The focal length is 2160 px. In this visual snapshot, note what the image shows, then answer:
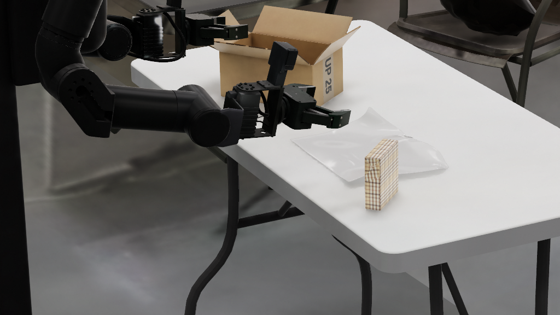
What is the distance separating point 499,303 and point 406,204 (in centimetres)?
144.6

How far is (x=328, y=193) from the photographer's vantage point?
13.165 ft

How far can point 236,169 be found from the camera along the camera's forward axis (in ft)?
15.702

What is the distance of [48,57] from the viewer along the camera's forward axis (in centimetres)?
368.2

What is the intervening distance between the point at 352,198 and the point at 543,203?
0.350m

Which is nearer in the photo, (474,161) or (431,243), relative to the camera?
(431,243)

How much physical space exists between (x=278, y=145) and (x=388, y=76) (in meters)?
0.452

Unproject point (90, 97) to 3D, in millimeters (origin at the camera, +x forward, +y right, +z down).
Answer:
(3694, -323, -102)

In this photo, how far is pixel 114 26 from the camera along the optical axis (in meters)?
4.222

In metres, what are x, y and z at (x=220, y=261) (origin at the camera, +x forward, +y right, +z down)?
(4.856, -0.134, 0.232)

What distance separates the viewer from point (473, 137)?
167.76 inches

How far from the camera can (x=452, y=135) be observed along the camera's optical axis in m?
4.275

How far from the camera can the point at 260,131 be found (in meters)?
3.939

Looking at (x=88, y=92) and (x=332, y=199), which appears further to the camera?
(x=332, y=199)

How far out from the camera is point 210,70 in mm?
4671

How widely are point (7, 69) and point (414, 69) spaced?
1103 millimetres

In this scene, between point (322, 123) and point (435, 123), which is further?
point (435, 123)
